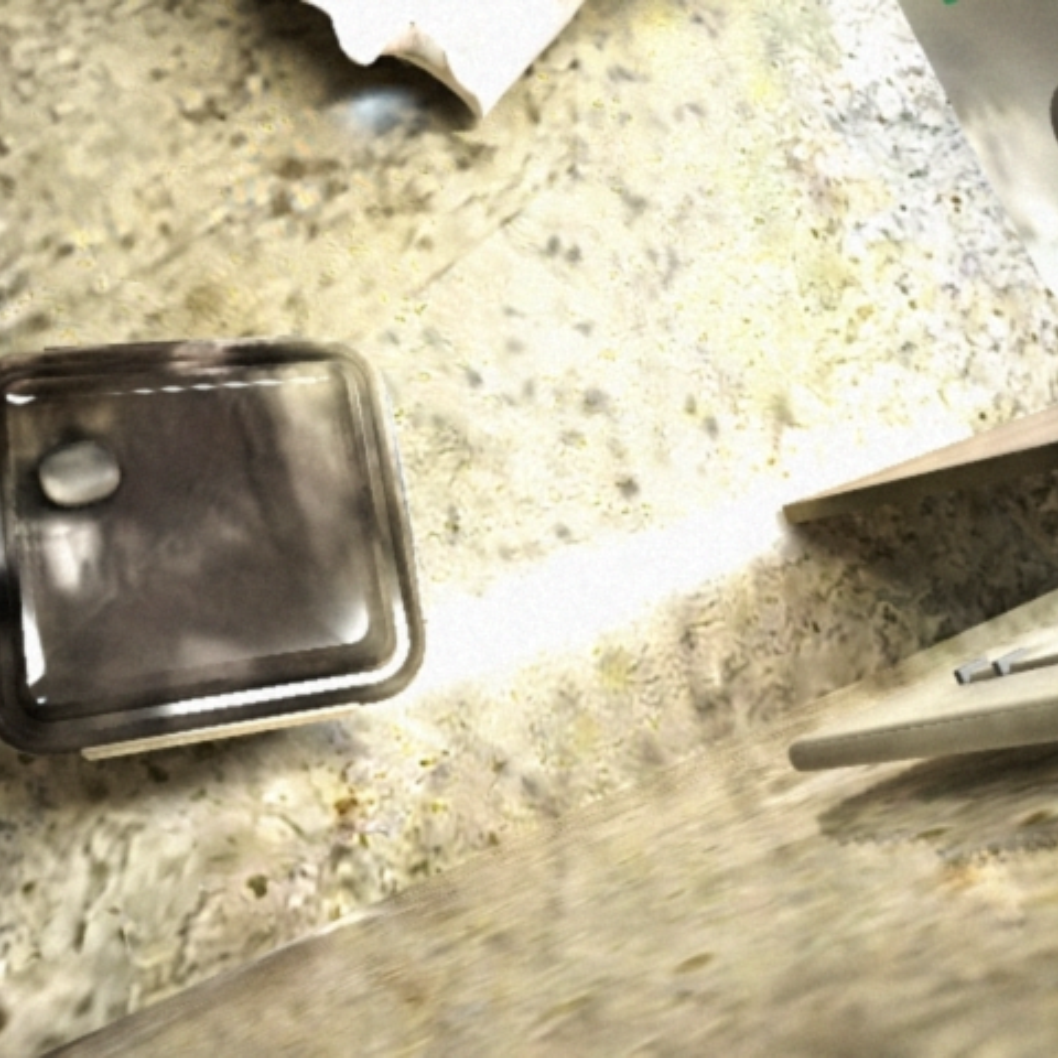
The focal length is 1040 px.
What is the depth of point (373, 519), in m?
0.32
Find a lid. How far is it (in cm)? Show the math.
Location: (234, 494)
Edges: (178, 339), (206, 740)
Apparent size = √((206 - 178)² + (740 - 339)²) = 402 px
Actual size ≈ 12.0 cm
Depth = focal length × actual size / apparent size = 1040 × 12.0 / 402 = 31.0 cm
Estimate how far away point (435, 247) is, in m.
0.43
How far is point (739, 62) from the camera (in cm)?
51.2
